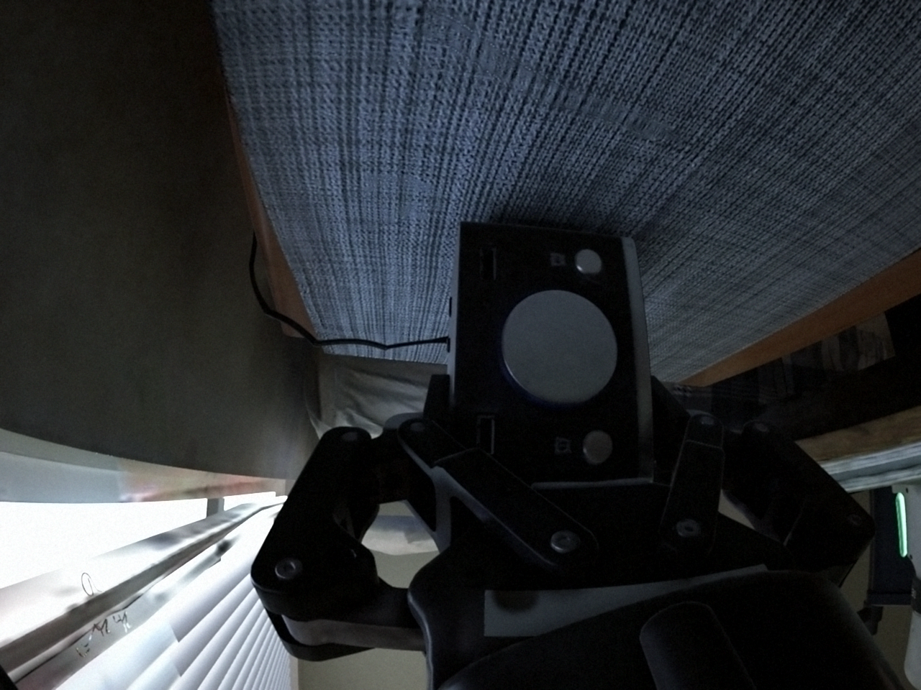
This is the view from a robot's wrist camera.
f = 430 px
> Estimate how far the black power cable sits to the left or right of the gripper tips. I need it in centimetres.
Left: 11.7 cm
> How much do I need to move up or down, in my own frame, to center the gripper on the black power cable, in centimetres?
Up: 2.0 cm
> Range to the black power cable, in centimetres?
Roughly 19.2 cm
